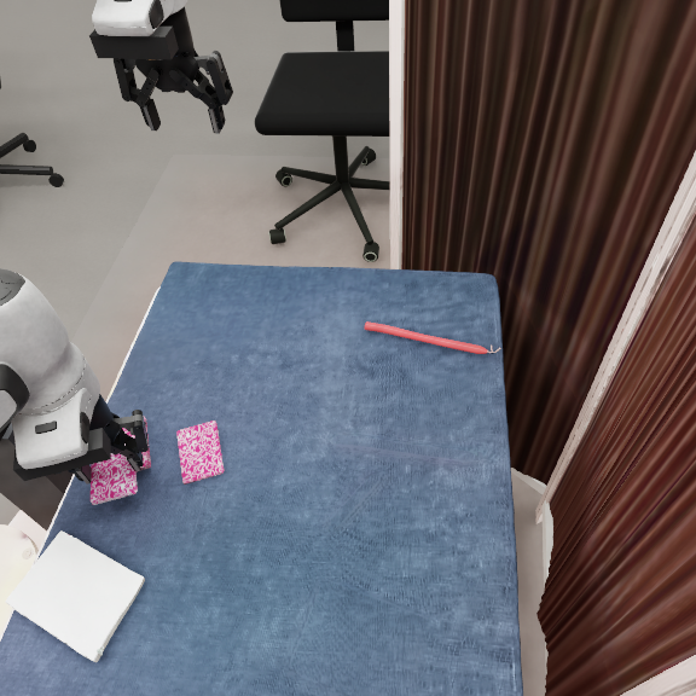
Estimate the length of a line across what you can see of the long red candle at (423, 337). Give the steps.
Actual size ≈ 20.9 cm
Edges: (364, 326), (496, 352)
Apparent size = √((496 − 364)² + (352 − 326)²) = 135 px
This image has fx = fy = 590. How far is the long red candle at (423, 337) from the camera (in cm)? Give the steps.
Depth = focal length × actual size / apparent size = 590 × 20.9 / 135 = 91.3 cm
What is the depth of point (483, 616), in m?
0.674
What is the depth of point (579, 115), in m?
0.757
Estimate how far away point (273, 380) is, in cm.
90.9
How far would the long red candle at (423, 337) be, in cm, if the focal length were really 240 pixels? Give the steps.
Depth = focal length × actual size / apparent size = 240 × 20.9 / 135 = 37.2 cm
